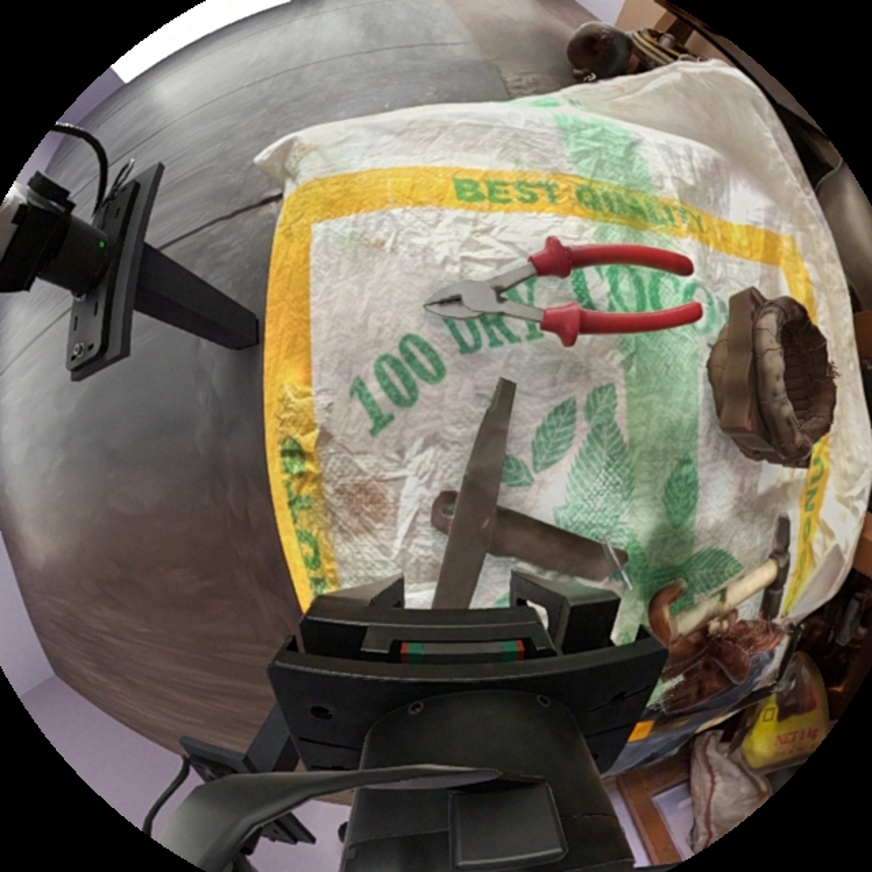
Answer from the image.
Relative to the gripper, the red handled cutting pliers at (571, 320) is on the right.
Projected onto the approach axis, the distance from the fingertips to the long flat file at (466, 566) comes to 30 mm.
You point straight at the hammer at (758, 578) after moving 273 mm to the right and 51 mm down.
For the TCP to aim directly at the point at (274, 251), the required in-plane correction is 127 mm to the left and 205 mm up.
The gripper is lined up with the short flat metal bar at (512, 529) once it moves 36 mm to the right and 17 mm up.
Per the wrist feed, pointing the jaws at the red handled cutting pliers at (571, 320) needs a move up.
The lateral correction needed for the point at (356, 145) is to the left.
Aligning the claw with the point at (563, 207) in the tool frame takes 79 mm to the right and 234 mm up.
